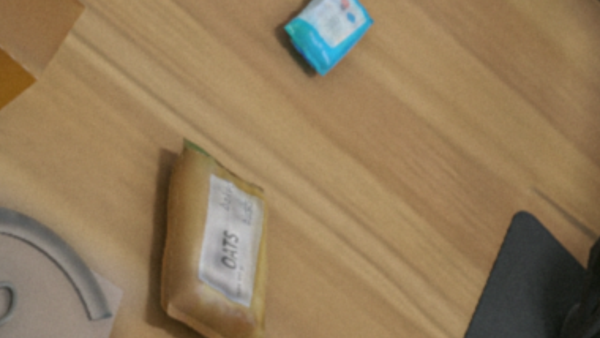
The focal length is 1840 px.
(1) Work out how far the golden-brown packet seen at [204, 281] is from the camera's viewpoint. [centimeters] A rough figure will do. Tell me briefly.
Solution: Its depth is about 110 cm.
(2) Identify the one closer to the camera: the surface at [185, 150] or the surface at [585, 272]. Tell me briefly.
Solution: The closer one is the surface at [185, 150].
(3) Depth estimate for the light blue packet seen at [316, 38], please. [centimeters] A rough figure will do. Tell me briefly.
Solution: Maybe 129 cm.
(4) Which is farther out, the surface at [534, 288] or the surface at [180, 283]? Tell me briefly.
Solution: The surface at [534, 288] lies farther out.
(5) Determine the distance from the light blue packet seen at [316, 38] to the golden-brown packet seen at [204, 281]. [centimeters] A rough figure will do. Tell me briefly.
Solution: They're about 26 cm apart.
